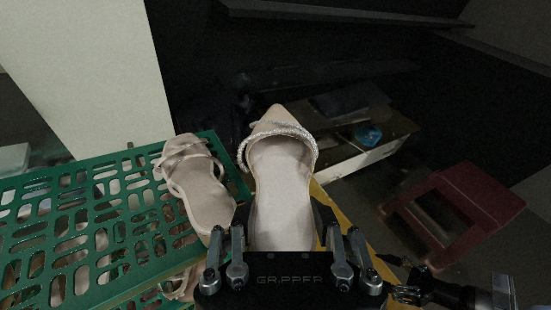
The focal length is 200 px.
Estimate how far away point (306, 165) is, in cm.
26.5
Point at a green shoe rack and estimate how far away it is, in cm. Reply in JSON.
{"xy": [112, 290], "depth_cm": 23.2}
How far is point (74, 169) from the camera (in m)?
0.333
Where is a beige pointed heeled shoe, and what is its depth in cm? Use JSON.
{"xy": [283, 173], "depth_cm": 24.3}
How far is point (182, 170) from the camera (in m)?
0.344
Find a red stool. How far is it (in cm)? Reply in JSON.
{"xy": [465, 195], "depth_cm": 100.7}
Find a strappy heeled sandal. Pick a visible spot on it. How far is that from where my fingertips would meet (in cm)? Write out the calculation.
Where the fingertips would meet: at (282, 197), depth ≈ 21.2 cm
Strappy heeled sandal: at (184, 176), depth ≈ 32.6 cm
Ahead = object depth − fingertip depth = 32.6 − 21.2 = 11.4 cm
Right of the fingertips ≈ -15.3 cm
Down from the fingertips ≈ -1.0 cm
Total distance = √(ahead² + right² + down²) = √(11.4² + (-15.3)² + (-1.0)²) = 19.1 cm
